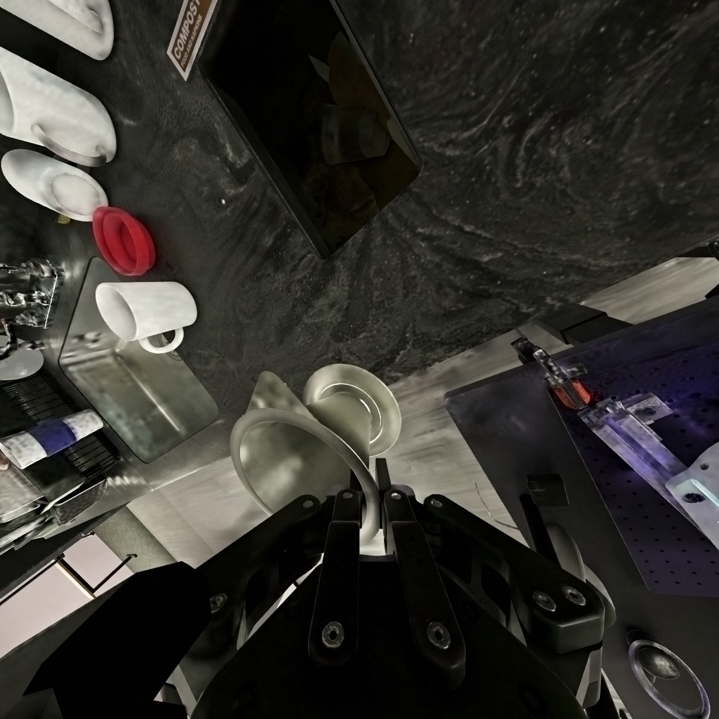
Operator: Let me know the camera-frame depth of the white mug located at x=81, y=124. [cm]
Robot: 28.0 cm
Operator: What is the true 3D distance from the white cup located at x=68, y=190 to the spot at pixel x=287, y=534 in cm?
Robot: 54.6 cm
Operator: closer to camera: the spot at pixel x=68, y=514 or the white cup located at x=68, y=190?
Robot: The white cup located at x=68, y=190
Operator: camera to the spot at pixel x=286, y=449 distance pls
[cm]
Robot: 17.7 cm
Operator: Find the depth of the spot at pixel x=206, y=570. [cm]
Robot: 7.3 cm
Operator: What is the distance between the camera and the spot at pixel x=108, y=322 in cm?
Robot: 32.8 cm
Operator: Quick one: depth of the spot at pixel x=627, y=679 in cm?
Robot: 52.3 cm
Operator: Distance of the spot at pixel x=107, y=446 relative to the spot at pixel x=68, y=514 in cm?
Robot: 27.6 cm
